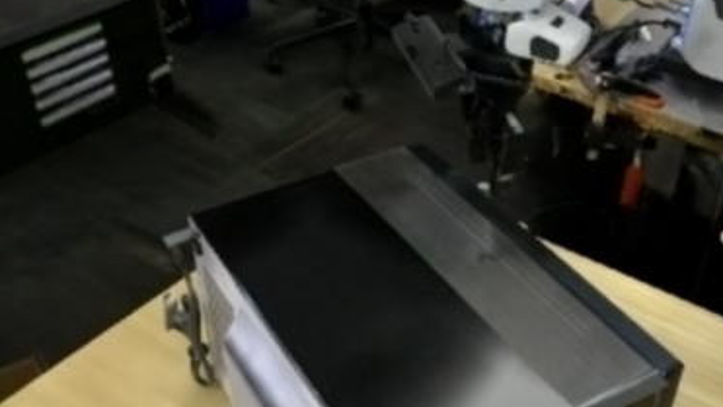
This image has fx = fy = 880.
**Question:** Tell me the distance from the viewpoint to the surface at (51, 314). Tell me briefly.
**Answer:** Estimated at 2.18m.

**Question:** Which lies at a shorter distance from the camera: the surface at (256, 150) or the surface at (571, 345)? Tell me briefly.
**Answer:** It's the surface at (571, 345).

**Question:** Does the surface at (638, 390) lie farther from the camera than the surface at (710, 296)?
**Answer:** no

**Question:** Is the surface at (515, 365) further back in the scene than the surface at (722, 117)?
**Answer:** no

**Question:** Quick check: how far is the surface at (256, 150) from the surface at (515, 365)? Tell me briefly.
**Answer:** roughly 2.06m

